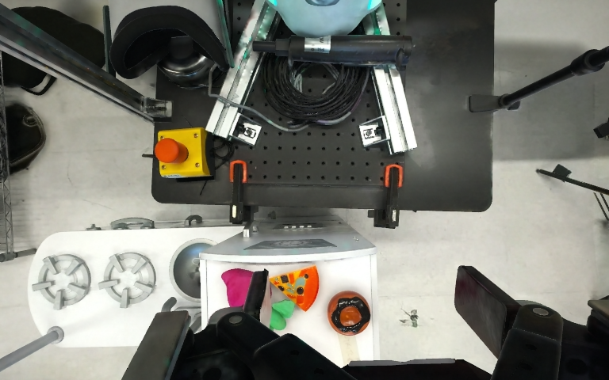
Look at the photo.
Query: is the camera less than 29 centimeters away from the black cylinder located at (361, 47)
(yes/no)
Result: no
Query: is the camera less than 31 centimeters away from the white panel located at (345, 239)
(yes/no)
Result: no
Query: is the camera less than 20 centimeters away from the orange pizza slice toy located at (301, 284)
(yes/no)
Result: no
Query: is the camera less than 100 centimeters away from the brown donut toy located at (354, 319)
(yes/no)
Result: yes
Query: is the camera less than 42 centimeters away from the yellow emergency stop box located at (194, 161)
(yes/no)
Result: no
Query: is the camera less than 40 centimeters away from the point at (327, 313)
(yes/no)
Result: no
Query: Is it the case that the point at (184, 278) lies farther from the camera than the point at (224, 81)? (yes/no)
Result: yes
